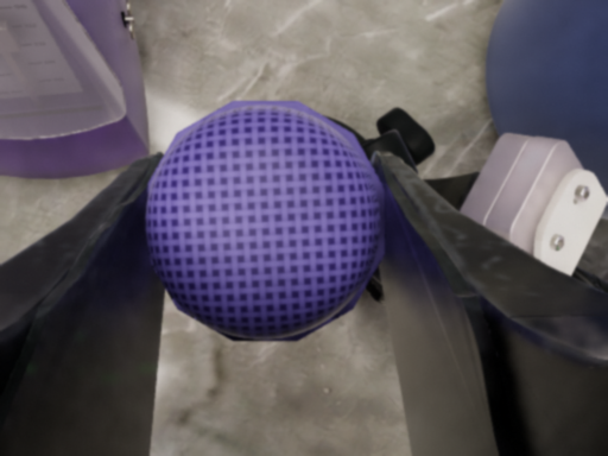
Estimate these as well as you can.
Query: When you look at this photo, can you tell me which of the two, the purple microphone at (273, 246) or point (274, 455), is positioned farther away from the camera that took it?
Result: Point (274, 455)
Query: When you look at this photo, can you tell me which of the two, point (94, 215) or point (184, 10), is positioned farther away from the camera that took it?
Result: Point (184, 10)
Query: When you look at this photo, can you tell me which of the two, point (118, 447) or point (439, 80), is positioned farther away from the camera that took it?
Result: Point (439, 80)
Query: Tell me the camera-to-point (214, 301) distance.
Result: 103mm
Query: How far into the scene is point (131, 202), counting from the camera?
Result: 113mm
